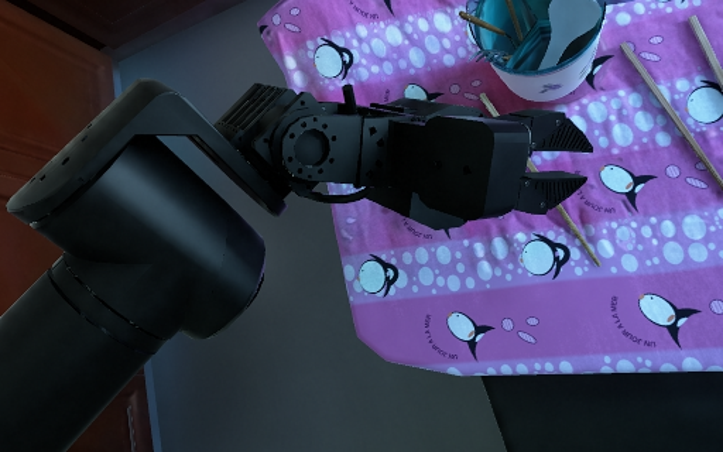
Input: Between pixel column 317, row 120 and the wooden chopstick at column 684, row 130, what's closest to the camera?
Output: pixel column 317, row 120
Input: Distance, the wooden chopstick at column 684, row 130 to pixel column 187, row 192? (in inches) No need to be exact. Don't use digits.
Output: twenty inches
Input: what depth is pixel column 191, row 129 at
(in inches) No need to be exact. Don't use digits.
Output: eleven inches
